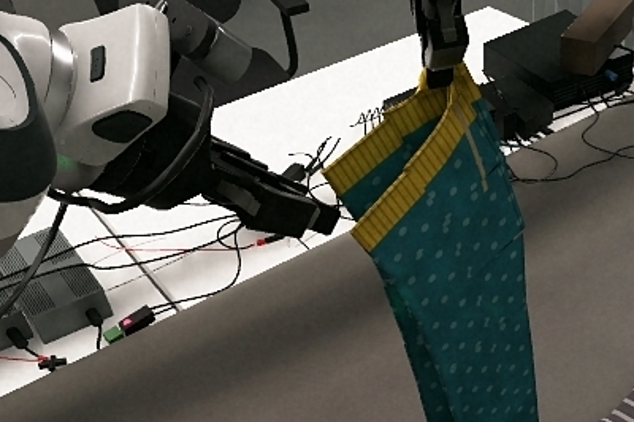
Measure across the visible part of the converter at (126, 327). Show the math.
Physical span ≈ 8.7 cm
Edge pixels: (106, 340), (153, 311)
Apparent span = √((153 − 106)² + (340 − 311)²) = 55 px
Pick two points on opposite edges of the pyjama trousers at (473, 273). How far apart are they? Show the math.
Physical span ≈ 14.6 cm
Edge pixels: (391, 307), (524, 254)
Apparent span = √((524 − 391)² + (307 − 254)²) = 143 px
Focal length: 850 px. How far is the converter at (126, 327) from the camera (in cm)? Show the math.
Depth = focal length × physical span / apparent span = 850 × 8.7 / 55 = 134.5 cm
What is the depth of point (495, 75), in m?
1.942
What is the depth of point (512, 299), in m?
0.898
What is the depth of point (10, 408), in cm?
125.4
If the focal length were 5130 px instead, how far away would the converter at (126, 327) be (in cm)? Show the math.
Depth = focal length × physical span / apparent span = 5130 × 8.7 / 55 = 811.5 cm
